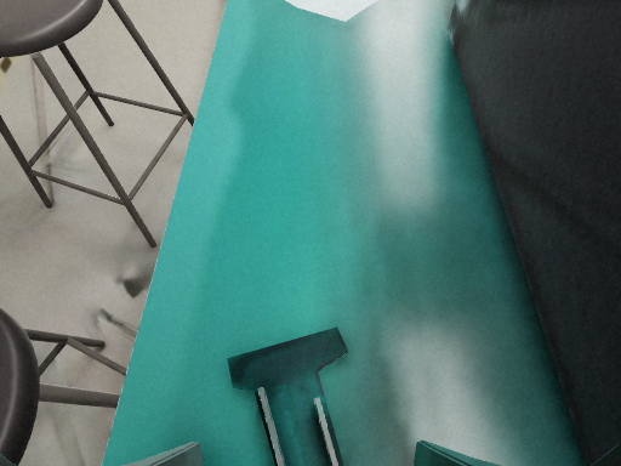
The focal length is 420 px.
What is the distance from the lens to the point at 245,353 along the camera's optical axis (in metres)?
0.17

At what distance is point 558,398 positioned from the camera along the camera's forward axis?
165 millimetres

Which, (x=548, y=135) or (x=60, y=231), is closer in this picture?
(x=548, y=135)

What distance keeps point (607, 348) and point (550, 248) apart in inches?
1.75

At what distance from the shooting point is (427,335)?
0.582ft

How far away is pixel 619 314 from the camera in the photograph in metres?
0.13

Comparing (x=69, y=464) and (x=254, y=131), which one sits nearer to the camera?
(x=254, y=131)

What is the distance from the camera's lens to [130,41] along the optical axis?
1.67 meters

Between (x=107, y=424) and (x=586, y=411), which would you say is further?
(x=107, y=424)

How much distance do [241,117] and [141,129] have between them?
1344mm

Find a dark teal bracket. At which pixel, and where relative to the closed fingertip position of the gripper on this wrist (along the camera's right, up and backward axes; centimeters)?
(306, 416), offset (-0.1, 0.6, -1.3)

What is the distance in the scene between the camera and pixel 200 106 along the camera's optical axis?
9.65 inches

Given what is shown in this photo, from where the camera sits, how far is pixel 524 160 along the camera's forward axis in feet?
0.61

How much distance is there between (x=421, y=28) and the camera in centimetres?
27.8

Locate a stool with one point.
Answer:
[36,20]

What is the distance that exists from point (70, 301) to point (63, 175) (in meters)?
0.45

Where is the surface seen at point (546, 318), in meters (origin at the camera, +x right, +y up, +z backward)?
(0.098, -0.036, -0.175)

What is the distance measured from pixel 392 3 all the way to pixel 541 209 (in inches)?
7.66

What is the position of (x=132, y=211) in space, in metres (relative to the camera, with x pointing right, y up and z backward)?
(-0.461, 0.055, -1.090)
